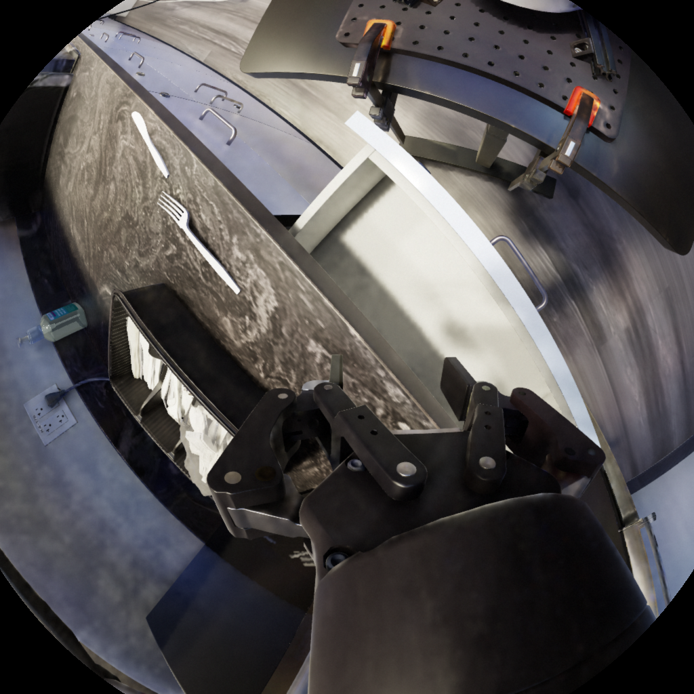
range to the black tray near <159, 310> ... 296 millimeters
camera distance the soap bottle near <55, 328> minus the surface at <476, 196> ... -428 millimeters
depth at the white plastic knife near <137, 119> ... 235 millimeters
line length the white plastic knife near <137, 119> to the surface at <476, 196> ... 994 millimeters
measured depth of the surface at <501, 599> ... 23 millimeters
